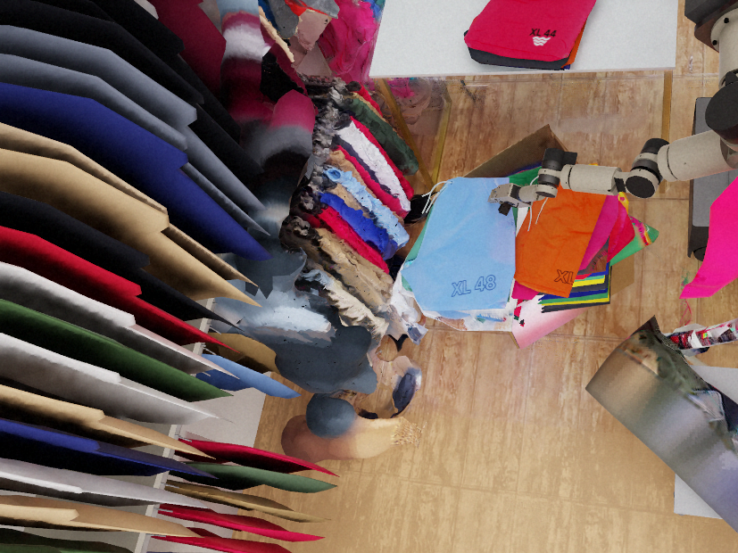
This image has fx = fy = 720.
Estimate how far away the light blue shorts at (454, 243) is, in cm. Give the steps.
True size ≈ 28.6 cm
Endpoints: (421, 243), (514, 245)
Size in pixels = sqrt((514 - 421)^2 + (245 - 243)^2) = 93 px
Depth = focal length * true size / size in pixels = 720 * 28.6 / 93 = 221.4 cm
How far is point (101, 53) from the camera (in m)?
1.229
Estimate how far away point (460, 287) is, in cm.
210.4
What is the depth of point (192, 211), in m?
1.514
